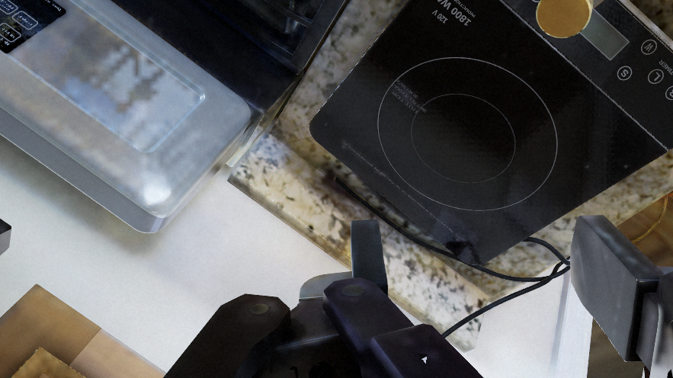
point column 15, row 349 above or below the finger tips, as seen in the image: below
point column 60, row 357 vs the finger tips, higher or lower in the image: lower
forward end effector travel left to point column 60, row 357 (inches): 4.0
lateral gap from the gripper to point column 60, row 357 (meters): 0.183 to the left
